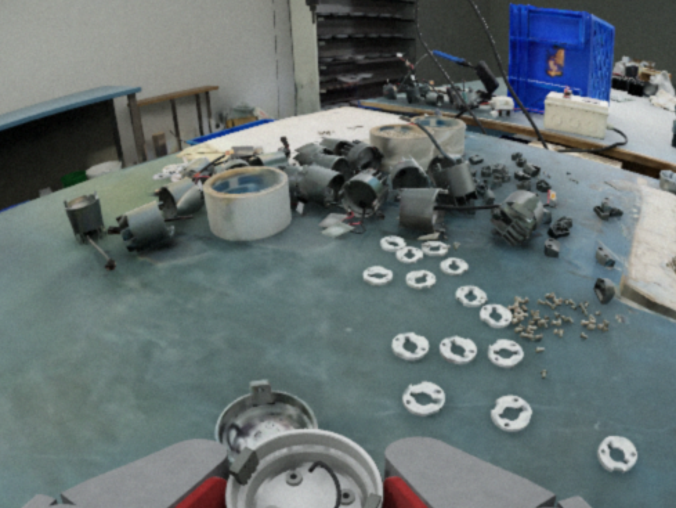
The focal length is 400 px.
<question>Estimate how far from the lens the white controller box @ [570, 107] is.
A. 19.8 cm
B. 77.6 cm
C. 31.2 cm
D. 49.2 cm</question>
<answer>B</answer>
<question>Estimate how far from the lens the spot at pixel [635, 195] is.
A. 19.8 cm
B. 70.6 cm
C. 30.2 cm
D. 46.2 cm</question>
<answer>D</answer>
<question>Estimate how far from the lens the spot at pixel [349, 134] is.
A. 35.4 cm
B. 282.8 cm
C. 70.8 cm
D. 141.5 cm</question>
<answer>C</answer>
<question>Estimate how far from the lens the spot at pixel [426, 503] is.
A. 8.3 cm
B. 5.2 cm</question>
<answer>A</answer>
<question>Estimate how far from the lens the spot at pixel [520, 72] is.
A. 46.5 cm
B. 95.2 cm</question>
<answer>B</answer>
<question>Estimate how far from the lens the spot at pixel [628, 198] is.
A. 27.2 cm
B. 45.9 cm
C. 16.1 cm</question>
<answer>B</answer>
